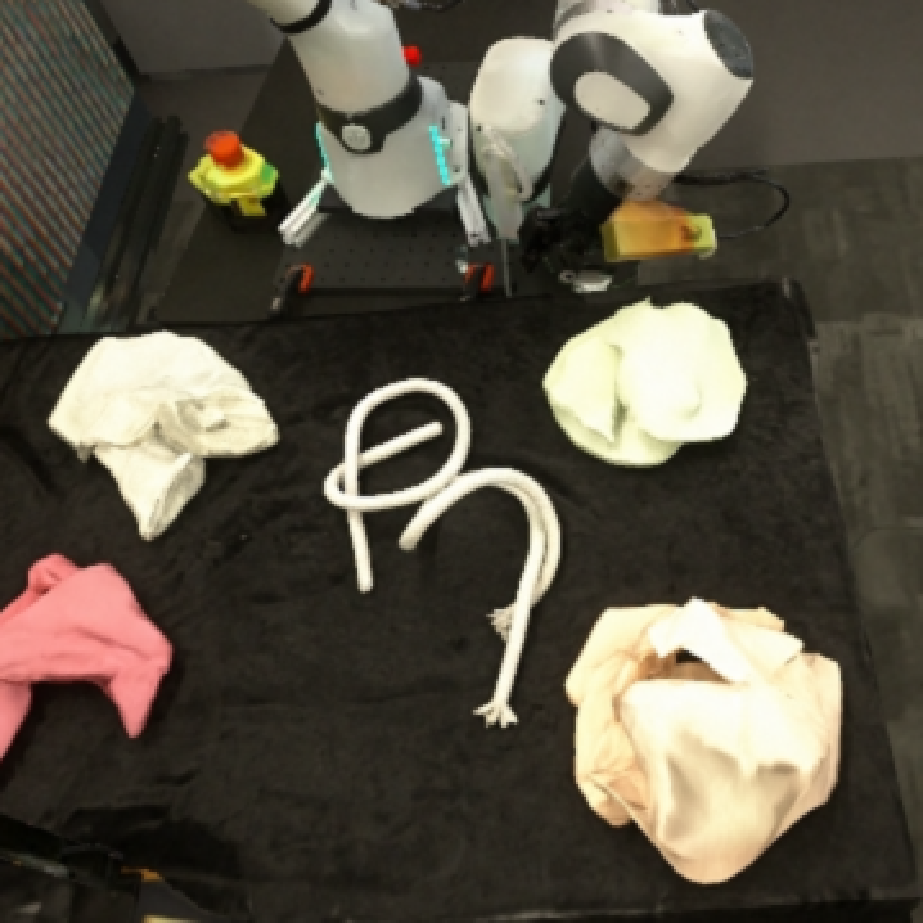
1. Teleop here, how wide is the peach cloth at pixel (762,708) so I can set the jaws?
19.6 centimeters
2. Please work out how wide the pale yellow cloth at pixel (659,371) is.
18.2 centimeters
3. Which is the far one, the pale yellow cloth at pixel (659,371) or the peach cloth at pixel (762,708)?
the pale yellow cloth
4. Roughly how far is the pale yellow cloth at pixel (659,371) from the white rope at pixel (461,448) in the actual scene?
19.8 centimeters
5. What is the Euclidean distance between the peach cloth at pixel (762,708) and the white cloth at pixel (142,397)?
65.0 centimeters
